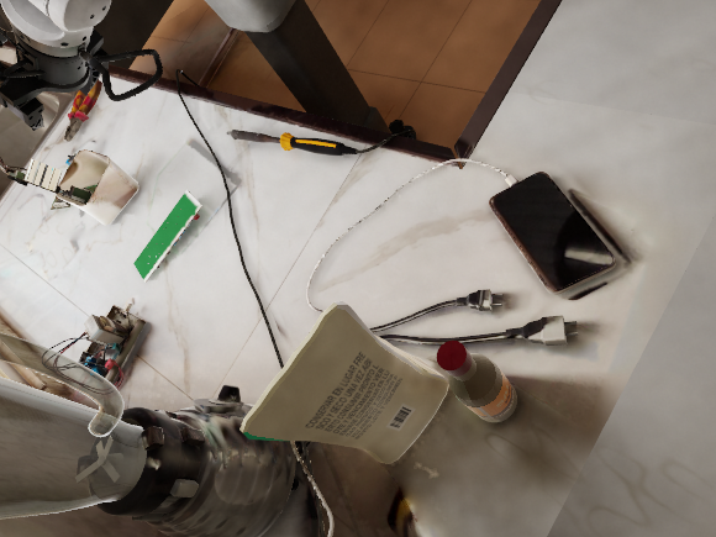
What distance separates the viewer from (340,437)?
418 millimetres

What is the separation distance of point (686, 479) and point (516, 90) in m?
0.53

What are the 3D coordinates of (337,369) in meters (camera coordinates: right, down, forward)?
(-0.014, 0.088, 0.388)

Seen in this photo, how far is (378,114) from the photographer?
1.24 m

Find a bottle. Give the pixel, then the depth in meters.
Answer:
(496,391), 0.418 meters

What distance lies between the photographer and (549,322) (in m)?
0.48

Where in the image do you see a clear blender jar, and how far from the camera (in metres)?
(12, 436), 0.362 metres

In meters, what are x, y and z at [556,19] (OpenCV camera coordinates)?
(0.286, -0.335, 0.712)

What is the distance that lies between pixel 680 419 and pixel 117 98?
72.3 cm

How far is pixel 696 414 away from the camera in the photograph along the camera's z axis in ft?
1.30

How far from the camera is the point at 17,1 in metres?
0.61

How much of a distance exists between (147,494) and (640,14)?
2.644 ft

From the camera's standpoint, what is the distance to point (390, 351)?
42.5 cm

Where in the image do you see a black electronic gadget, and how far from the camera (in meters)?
(549, 227), 0.553 meters

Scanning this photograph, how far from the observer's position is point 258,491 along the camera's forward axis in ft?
1.72

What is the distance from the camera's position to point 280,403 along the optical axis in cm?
37.2

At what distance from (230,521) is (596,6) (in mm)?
805
